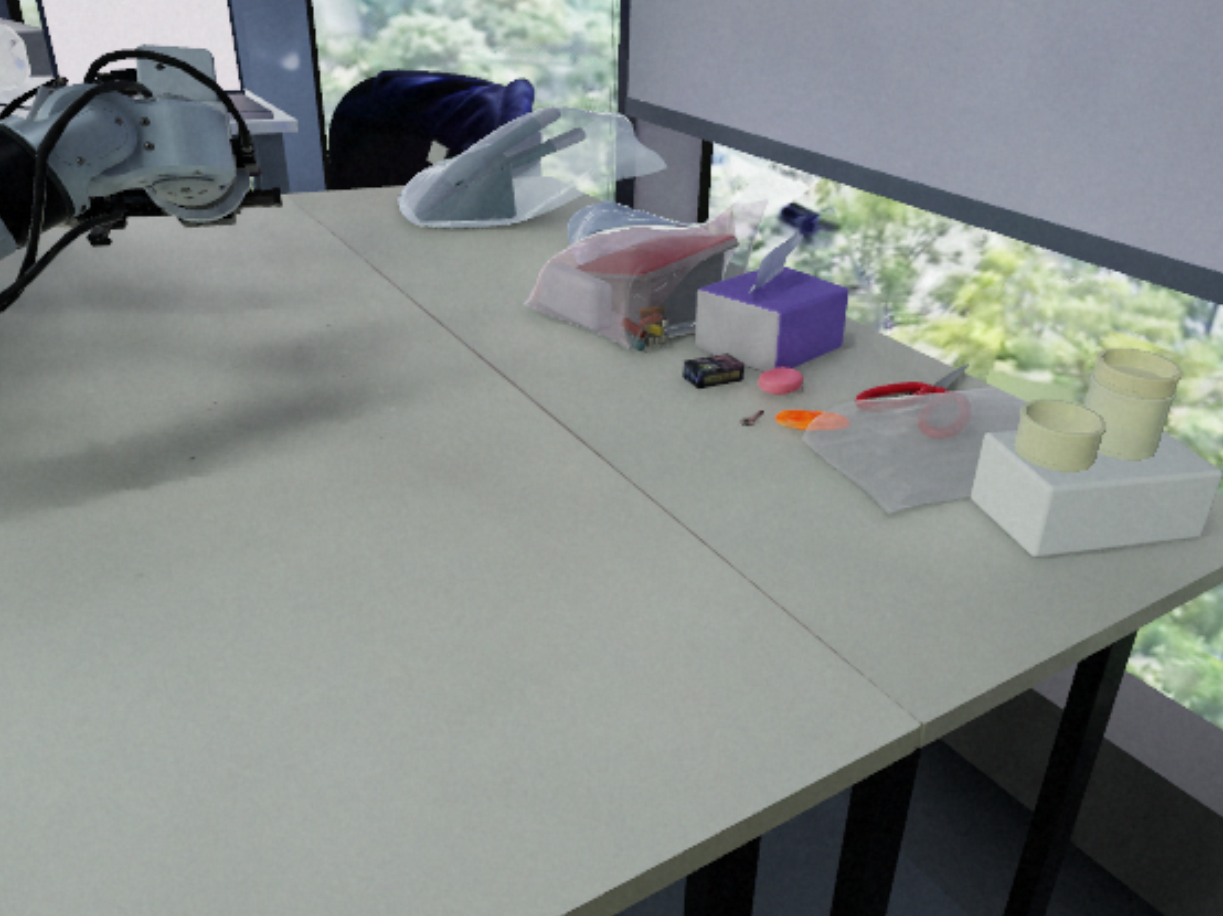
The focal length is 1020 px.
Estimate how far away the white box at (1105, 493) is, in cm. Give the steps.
Real size ≈ 17.2 cm
Edge pixels: (971, 493), (1215, 493)
Size in the image = 1215 − 971 = 244 px
Depth = focal length × real size / size in the image = 1020 × 17.2 / 244 = 71.9 cm
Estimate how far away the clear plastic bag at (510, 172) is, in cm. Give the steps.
Real size ≈ 33.9 cm
Edge pixels: (402, 212), (633, 127)
Size in the image = √((633 − 402)² + (212 − 127)²) = 246 px
Depth = focal length × real size / size in the image = 1020 × 33.9 / 246 = 140.6 cm
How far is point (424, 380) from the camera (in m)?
0.889
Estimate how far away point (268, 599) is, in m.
0.601
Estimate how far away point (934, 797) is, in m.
1.547
